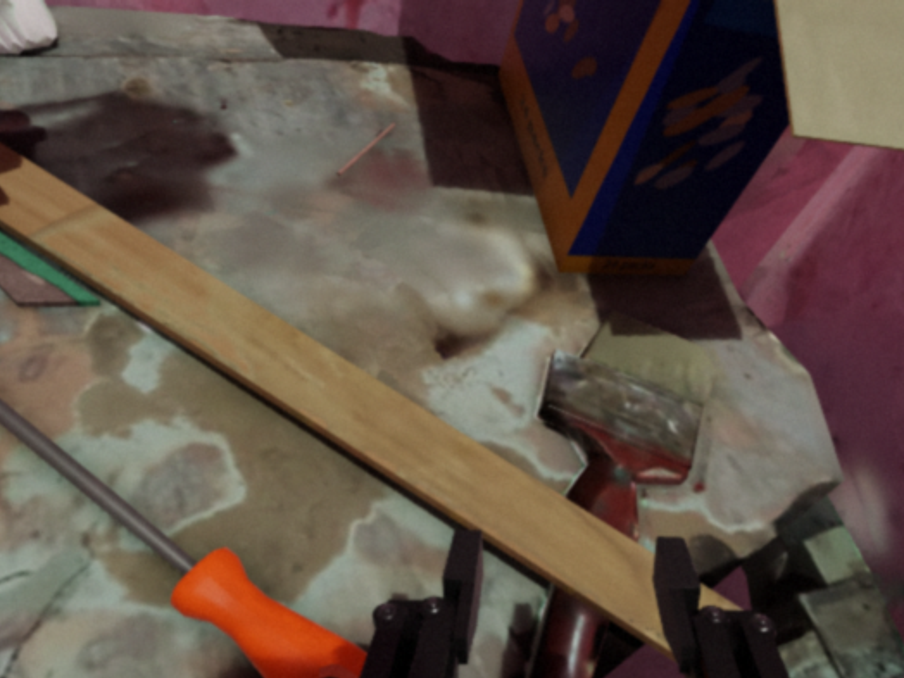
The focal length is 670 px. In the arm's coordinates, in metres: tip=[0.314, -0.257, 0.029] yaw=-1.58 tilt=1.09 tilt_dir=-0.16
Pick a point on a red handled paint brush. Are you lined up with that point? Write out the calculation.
Red handled paint brush: pixel (640, 440)
Where the gripper would land if it went straight down: (462, 671)
Offset right in the picture ≈ 0.081 m
Offset up in the picture ≈ 0.121 m
Picture right, in the arm's axes = (cos(yaw), sin(yaw)) = (cos(-1.58), sin(-1.58)) = (-0.009, -1.000)
Picture up, in the arm's axes = (-sin(yaw), cos(yaw)) = (1.000, -0.009)
Move = offset right * picture right + offset up * picture up = 0.081 * (-0.009, -1.000) + 0.121 * (1.000, -0.009) = (0.120, -0.082) m
New position = tip + move = (0.314, -0.257) + (0.120, -0.082) = (0.434, -0.339) m
Distance to move = sqrt(0.120^2 + (-0.082)^2) = 0.145 m
Lined up (within 0.02 m)? 0.145 >= 0.02, so no
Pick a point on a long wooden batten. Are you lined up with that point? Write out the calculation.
Long wooden batten: pixel (359, 421)
Where the gripper would land if it went straight down: (462, 671)
Offset right in the picture ≈ -0.063 m
Offset up in the picture ≈ 0.097 m
Picture right, in the arm's axes = (cos(yaw), sin(yaw)) = (cos(-1.58), sin(-1.58)) = (-0.009, -1.000)
Picture up, in the arm's axes = (-sin(yaw), cos(yaw)) = (1.000, -0.009)
Move = offset right * picture right + offset up * picture up = -0.063 * (-0.009, -1.000) + 0.097 * (1.000, -0.009) = (0.098, 0.062) m
New position = tip + move = (0.314, -0.257) + (0.098, 0.062) = (0.412, -0.195) m
Distance to move = sqrt(0.098^2 + 0.062^2) = 0.116 m
Lined up (within 0.02 m)? 0.116 >= 0.02, so no
